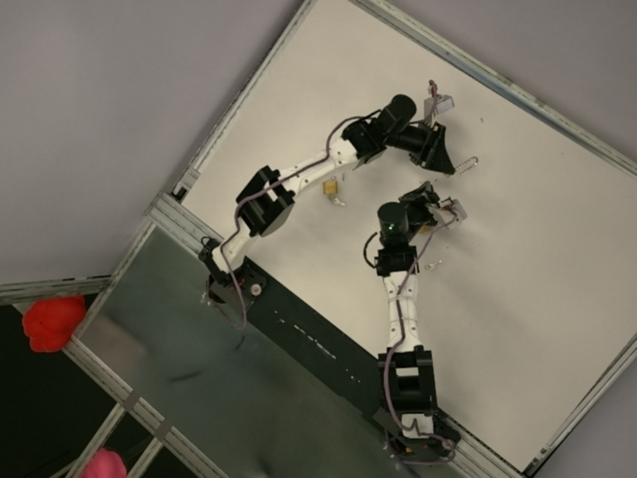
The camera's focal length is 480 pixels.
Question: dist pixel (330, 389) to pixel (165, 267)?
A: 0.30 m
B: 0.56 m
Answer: B: 0.56 m

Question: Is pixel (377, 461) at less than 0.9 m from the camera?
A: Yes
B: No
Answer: B: No

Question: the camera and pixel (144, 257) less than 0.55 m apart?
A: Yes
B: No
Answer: B: No

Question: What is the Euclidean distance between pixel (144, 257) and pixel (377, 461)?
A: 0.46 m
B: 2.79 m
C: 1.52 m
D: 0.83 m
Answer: D: 0.83 m

